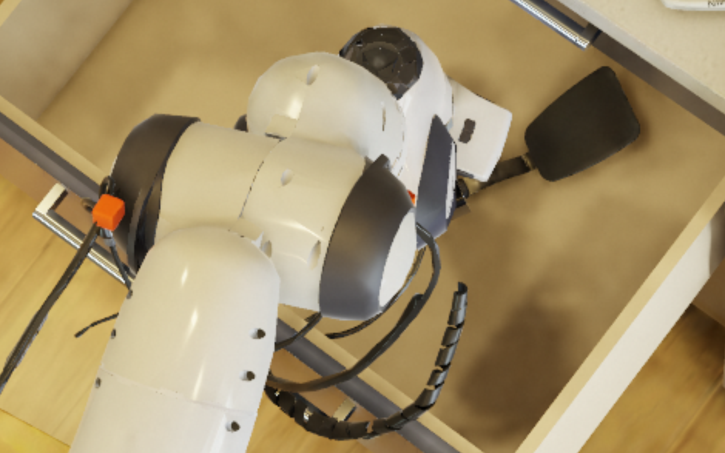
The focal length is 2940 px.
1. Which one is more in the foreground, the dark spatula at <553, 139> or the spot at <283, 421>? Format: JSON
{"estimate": "dark spatula at <553, 139>"}
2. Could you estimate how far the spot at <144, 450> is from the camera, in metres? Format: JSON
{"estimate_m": 1.91}
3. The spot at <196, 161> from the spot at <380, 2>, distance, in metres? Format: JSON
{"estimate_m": 0.86}
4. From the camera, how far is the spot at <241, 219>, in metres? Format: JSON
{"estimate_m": 1.98}
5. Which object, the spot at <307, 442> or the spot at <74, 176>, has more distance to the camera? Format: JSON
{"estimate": "spot at <307, 442>"}
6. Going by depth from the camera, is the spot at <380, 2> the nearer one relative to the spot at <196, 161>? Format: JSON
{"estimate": false}
